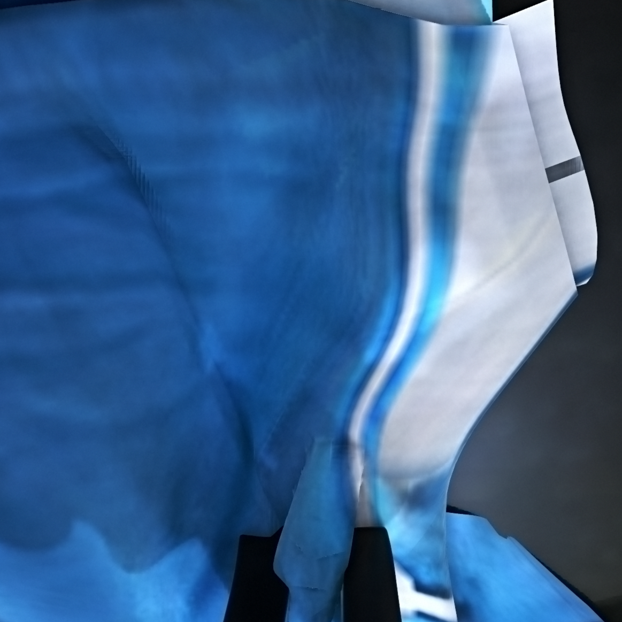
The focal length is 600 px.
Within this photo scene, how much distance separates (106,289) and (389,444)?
0.047m

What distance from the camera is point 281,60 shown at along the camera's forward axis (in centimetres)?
7.5

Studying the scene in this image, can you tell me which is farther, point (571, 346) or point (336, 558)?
point (571, 346)

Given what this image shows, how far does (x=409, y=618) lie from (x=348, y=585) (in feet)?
0.099

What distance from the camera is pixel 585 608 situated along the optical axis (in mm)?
143

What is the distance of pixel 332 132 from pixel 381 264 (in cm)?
1.9

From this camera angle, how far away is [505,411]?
0.131 m

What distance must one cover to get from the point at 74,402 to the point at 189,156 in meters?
0.038

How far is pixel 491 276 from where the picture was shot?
3.14 inches

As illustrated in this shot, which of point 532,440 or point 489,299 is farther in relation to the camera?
point 532,440

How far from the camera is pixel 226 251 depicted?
8.9 centimetres

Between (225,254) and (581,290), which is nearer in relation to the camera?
(225,254)

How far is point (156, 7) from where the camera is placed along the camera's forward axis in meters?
0.073

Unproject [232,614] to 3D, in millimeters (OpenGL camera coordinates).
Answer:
(-10, -39, -78)

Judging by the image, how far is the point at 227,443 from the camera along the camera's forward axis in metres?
0.094

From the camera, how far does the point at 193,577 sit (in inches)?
3.92

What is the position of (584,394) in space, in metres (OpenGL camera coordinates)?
(0.059, -0.018, -0.130)

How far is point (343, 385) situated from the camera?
0.085 metres

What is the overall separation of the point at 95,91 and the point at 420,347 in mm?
55

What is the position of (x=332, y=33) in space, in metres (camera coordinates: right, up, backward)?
(0.003, 0.033, -0.072)
